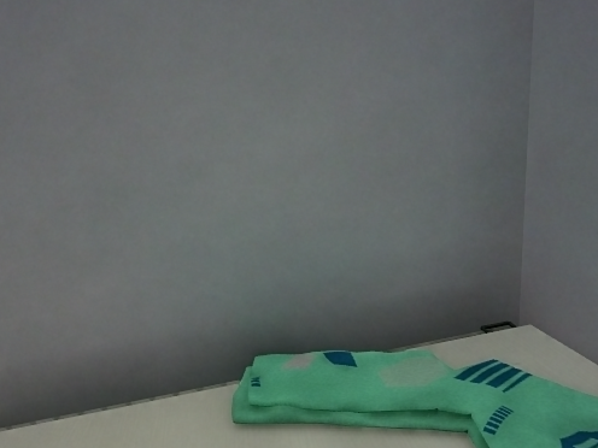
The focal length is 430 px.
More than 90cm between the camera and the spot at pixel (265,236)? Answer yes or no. no
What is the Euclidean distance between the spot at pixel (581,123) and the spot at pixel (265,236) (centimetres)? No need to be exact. approximately 31cm
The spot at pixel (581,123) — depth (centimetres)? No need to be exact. approximately 40cm
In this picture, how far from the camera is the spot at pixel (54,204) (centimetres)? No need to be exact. approximately 41cm
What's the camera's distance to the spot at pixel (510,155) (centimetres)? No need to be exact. approximately 47cm
